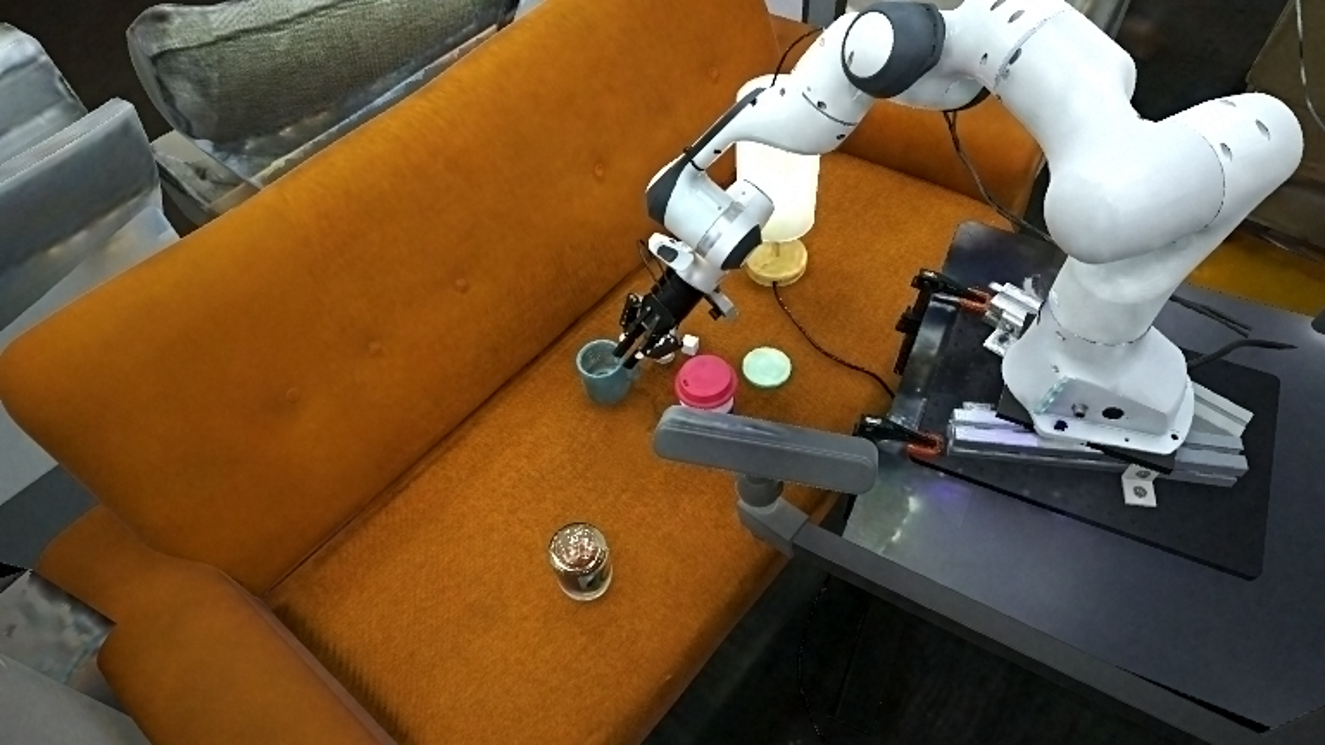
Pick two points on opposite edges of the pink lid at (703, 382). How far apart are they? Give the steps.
Actual size ≈ 9.6 cm
Edge pixels: (675, 382), (737, 382)
Apparent size = 737 − 675 = 62 px
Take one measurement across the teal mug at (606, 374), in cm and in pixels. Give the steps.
Actual size ≈ 11.2 cm
Edge pixels: (580, 350), (627, 393)
Apparent size = √((627 − 580)² + (393 − 350)²) = 64 px
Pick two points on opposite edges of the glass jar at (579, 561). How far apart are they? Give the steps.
Actual size ≈ 8.1 cm
Edge pixels: (554, 570), (608, 552)
Apparent size = √((608 − 554)² + (570 − 552)²) = 57 px
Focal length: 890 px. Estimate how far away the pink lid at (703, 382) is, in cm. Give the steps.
Distance from the camera = focal length × actual size / apparent size = 890 × 9.6 / 62 = 137.8 cm
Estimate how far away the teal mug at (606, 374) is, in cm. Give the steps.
Distance from the camera = focal length × actual size / apparent size = 890 × 11.2 / 64 = 155.8 cm
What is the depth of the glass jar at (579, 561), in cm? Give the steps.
Distance from the camera = focal length × actual size / apparent size = 890 × 8.1 / 57 = 126.5 cm
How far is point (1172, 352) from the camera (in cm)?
103.2
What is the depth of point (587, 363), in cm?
155.8
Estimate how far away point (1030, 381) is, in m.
1.068
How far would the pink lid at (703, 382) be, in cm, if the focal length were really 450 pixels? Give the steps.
Distance from the camera = focal length × actual size / apparent size = 450 × 9.6 / 62 = 69.7 cm
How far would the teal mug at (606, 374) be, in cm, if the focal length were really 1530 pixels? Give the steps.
Distance from the camera = focal length × actual size / apparent size = 1530 × 11.2 / 64 = 267.8 cm
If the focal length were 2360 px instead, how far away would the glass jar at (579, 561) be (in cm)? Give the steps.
Distance from the camera = focal length × actual size / apparent size = 2360 × 8.1 / 57 = 335.4 cm
